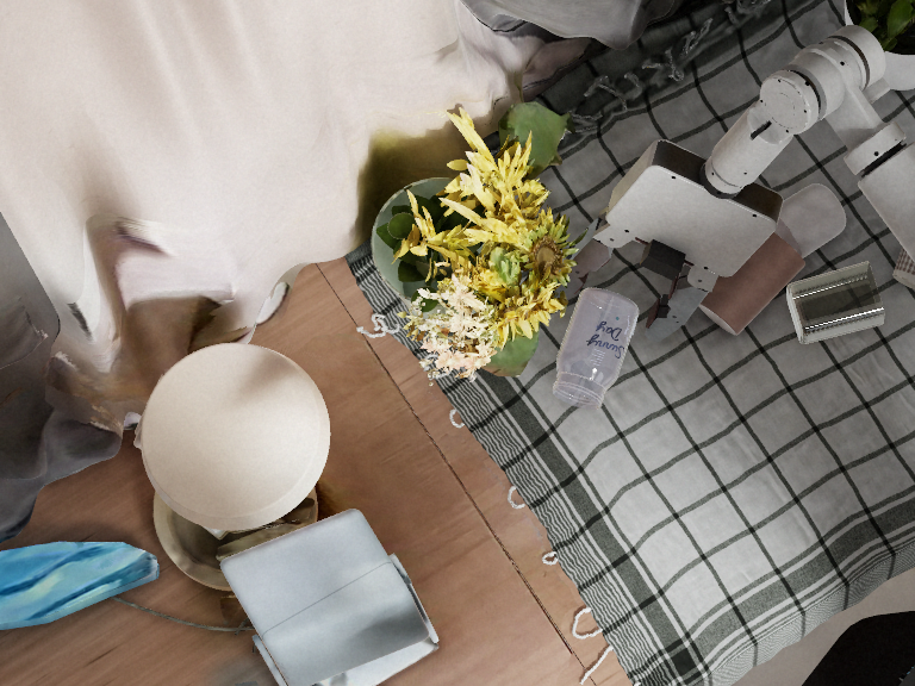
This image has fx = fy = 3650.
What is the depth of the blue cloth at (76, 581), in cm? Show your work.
True span ≈ 7.4 cm
Endpoints: (70, 542), (81, 608)
Apparent span = sqrt((81 - 70)^2 + (608 - 542)^2) = 67 px
Distance = focal length * true span / apparent span = 3650 * 7.4 / 67 = 403.1 cm
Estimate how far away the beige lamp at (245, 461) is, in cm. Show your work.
True span ≈ 19.0 cm
Endpoints: (152, 485), (329, 440)
Apparent span = sqrt((329 - 152)^2 + (485 - 440)^2) = 183 px
Distance = focal length * true span / apparent span = 3650 * 19.0 / 183 = 379.0 cm
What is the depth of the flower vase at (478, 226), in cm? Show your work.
True span ≈ 29.6 cm
Endpoints: (466, 112), (494, 374)
Apparent span = sqrt((494 - 466)^2 + (374 - 112)^2) = 263 px
Distance = focal length * true span / apparent span = 3650 * 29.6 / 263 = 410.8 cm
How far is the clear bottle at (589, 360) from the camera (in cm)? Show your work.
True span ≈ 13.7 cm
Endpoints: (573, 406), (614, 291)
Apparent span = sqrt((614 - 573)^2 + (406 - 291)^2) = 122 px
Distance = focal length * true span / apparent span = 3650 * 13.7 / 122 = 409.9 cm
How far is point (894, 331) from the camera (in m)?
4.072
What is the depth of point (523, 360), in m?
3.963
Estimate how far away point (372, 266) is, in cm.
412.3
